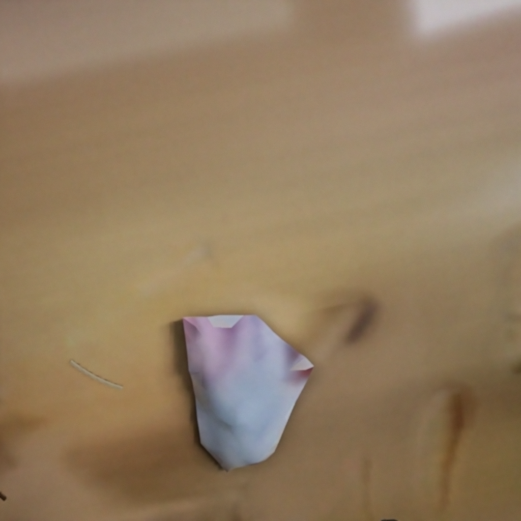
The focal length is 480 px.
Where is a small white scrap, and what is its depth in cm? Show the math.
Pixel: (262, 385)
Opposite edges: (245, 315), (262, 461)
Apparent size = √((262 − 245)² + (461 − 315)²) = 147 px
Actual size ≈ 3.7 cm
Distance from the camera = focal length × actual size / apparent size = 480 × 3.7 / 147 = 12.1 cm
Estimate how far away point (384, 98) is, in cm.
11.3
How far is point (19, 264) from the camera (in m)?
0.117
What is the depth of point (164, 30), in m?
0.107
